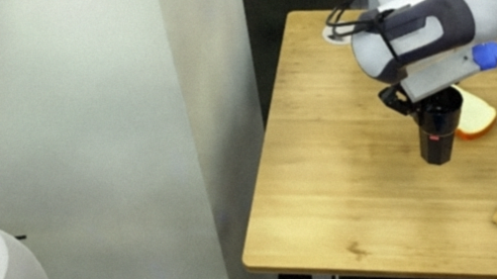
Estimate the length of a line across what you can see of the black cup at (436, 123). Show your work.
Physical size ≈ 6.1 cm
Endpoints: (422, 121), (457, 128)
Apparent size = √((457 − 422)² + (128 − 121)²) = 36 px
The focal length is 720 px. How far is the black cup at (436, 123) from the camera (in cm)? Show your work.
Distance = focal length × physical size / apparent size = 720 × 6.1 / 36 = 122.0 cm
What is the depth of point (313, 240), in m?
1.25
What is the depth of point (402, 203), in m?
1.29
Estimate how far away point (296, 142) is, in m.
1.44
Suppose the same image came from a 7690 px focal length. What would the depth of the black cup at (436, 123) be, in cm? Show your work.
Distance = focal length × physical size / apparent size = 7690 × 6.1 / 36 = 1303.0 cm
